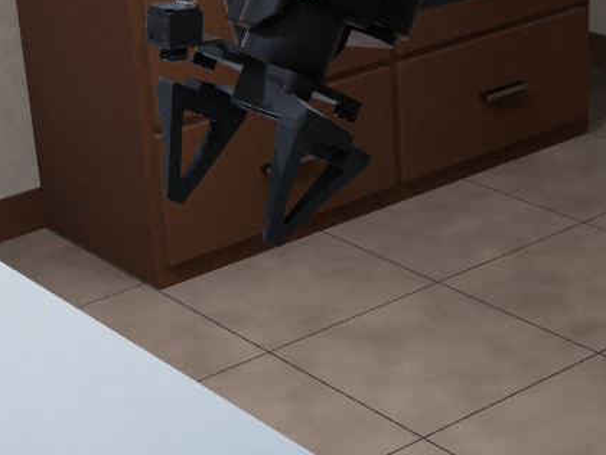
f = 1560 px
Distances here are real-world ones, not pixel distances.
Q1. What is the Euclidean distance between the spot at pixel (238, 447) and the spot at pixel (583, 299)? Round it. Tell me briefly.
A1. Roughly 1.9m.

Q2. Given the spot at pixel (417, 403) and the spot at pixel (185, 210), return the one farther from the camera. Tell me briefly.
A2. That would be the spot at pixel (185, 210).

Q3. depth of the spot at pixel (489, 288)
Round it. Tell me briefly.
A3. It's roughly 2.9m from the lens.

